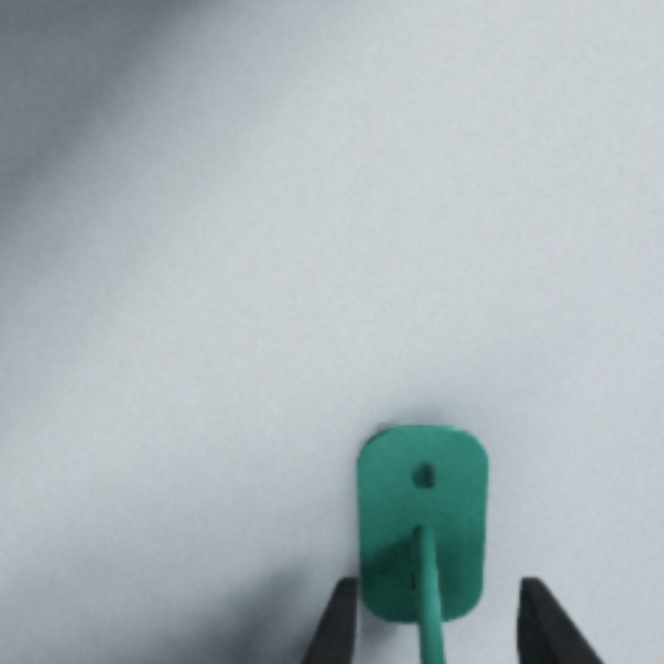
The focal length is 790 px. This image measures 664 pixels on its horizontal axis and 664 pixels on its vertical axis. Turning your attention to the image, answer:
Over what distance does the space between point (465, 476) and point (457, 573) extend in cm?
2.3

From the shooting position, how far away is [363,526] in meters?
0.15

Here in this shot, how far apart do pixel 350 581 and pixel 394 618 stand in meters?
0.04

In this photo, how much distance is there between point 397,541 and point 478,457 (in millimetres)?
24

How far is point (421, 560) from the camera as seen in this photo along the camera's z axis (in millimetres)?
142

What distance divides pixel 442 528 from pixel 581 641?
3.9 cm

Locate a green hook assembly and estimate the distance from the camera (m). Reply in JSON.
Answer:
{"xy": [408, 552], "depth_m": 0.152}

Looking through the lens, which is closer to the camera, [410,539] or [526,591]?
[526,591]

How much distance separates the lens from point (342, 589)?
12.9cm

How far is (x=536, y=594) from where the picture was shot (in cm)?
12.6

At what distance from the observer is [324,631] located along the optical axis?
11.8 cm

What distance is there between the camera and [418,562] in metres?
0.14

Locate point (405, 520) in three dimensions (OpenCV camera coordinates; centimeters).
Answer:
(1.4, 3.3, 14.8)

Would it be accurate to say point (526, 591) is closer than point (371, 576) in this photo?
Yes

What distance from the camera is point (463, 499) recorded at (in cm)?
14.5

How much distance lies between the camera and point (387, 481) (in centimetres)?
14.4

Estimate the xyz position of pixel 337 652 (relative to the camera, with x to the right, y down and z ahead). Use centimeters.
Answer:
(0.1, 4.2, 11.3)
